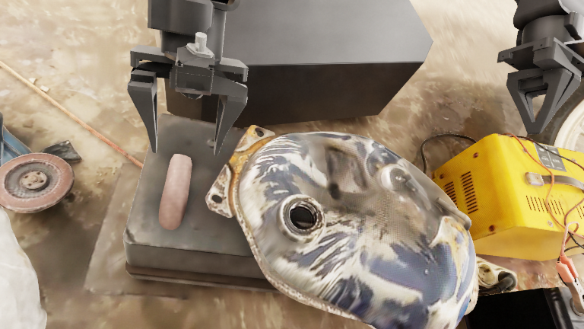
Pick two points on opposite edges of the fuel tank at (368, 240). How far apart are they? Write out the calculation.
True span ≈ 39.9 cm
Edge pixels: (229, 157), (475, 304)
Apparent span = √((475 − 229)² + (304 − 157)²) = 287 px
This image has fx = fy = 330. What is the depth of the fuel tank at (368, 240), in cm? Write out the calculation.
Distance from the camera = focal length × true span ÷ apparent span = 330 × 39.9 ÷ 287 = 45.9 cm
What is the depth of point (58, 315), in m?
0.546
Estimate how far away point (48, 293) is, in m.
0.556
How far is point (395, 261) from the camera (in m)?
0.410
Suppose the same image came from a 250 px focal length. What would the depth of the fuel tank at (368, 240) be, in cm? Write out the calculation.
Distance from the camera = focal length × true span ÷ apparent span = 250 × 39.9 ÷ 287 = 34.8 cm
